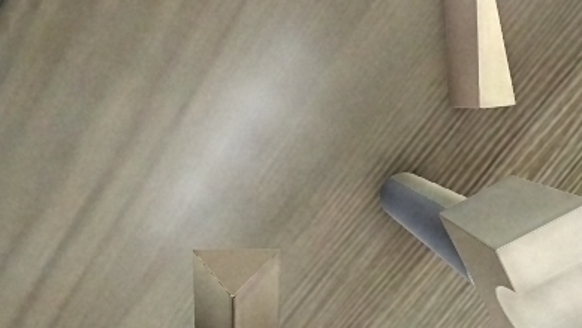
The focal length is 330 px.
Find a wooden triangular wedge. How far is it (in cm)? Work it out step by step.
Location: (479, 77)
Opposite edges: (446, 21), (498, 15)
Apparent size = √((498 − 446)² + (21 − 15)²) = 52 px
True size ≈ 2.8 cm
Distance = focal length × true size ÷ apparent size = 330 × 2.8 ÷ 52 = 17.8 cm
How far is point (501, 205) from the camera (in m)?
0.10
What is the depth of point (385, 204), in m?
0.20
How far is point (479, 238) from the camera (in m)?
0.10
